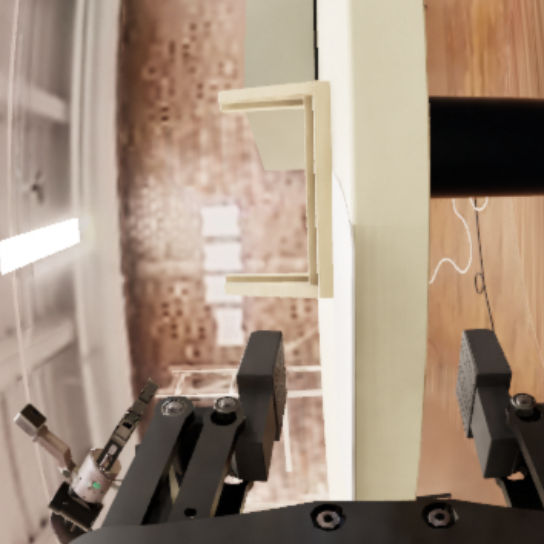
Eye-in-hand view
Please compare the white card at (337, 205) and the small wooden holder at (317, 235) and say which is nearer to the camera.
It's the white card.

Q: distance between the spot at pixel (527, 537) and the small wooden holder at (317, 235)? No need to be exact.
8 inches

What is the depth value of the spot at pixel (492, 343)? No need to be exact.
Depth: 5 inches.

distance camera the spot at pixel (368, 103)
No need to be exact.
Roughly 6 inches.

